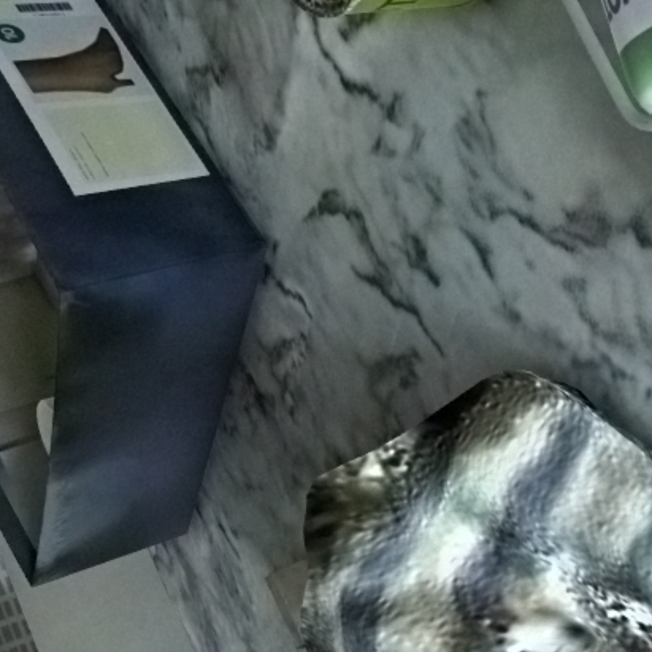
real distance the crumpled cloth located at x=595, y=617 to the dark blue open box located at x=65, y=115: 16.0 inches
real distance point x=11, y=233 to point x=0, y=216: 0.9 inches
real distance point x=256, y=303 to point x=368, y=398: 4.5 inches
real distance point x=294, y=348 to point x=278, y=372: 1.2 inches
extra camera distance the dark blue open box located at x=65, y=115 compared to the crumpled cloth located at x=595, y=617: 8.9 inches
point x=0, y=216 depth beyond point x=278, y=372: 10.0 inches
